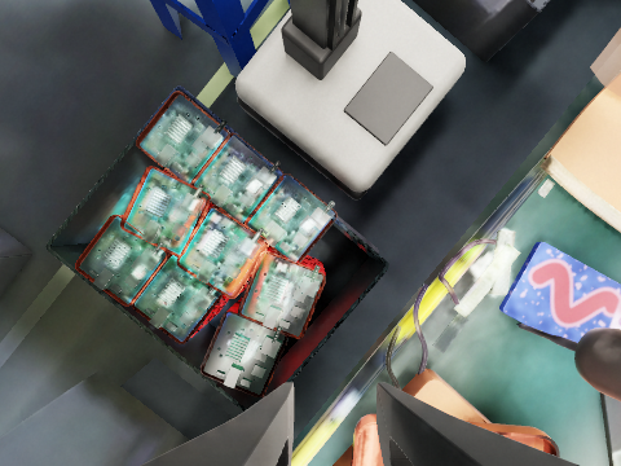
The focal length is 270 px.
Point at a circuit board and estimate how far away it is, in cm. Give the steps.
Location: (177, 205)
Edges: (151, 243), (179, 182)
Apparent span = √((179 − 151)² + (243 − 182)²) = 67 px
Actual span ≈ 12.0 cm
Distance from the camera = focal length × actual span / apparent span = 270 × 12.0 / 67 = 48.4 cm
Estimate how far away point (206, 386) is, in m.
0.95
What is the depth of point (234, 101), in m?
0.91
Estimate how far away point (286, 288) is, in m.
0.49
